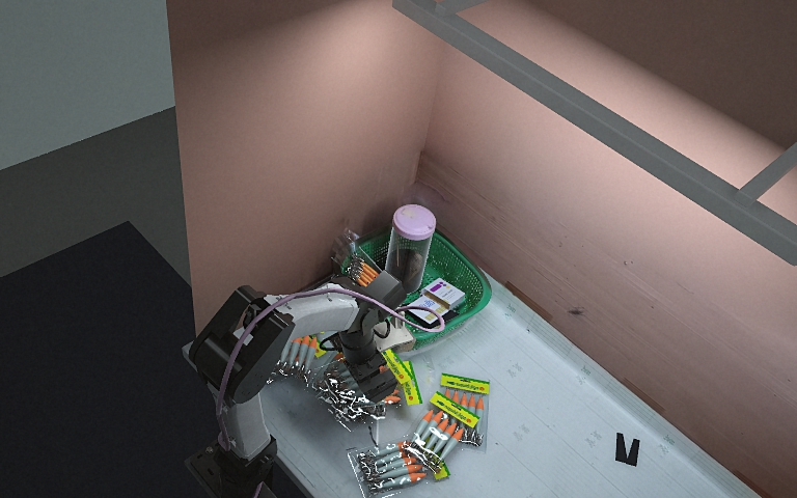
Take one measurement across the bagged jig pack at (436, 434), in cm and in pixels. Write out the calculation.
Physical span ≈ 9.9 cm
Edges: (414, 419), (459, 450)
Span in the image = √((459 - 414)² + (450 - 419)²) = 55 px
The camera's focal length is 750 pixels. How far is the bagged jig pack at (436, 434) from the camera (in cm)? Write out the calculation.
Depth = focal length × physical span / span in the image = 750 × 9.9 / 55 = 135.0 cm
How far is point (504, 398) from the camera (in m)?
1.484
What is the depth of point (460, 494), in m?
1.330
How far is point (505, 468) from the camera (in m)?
1.378
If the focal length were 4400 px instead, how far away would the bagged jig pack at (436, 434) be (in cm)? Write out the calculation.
Depth = focal length × physical span / span in the image = 4400 × 9.9 / 55 = 792.0 cm
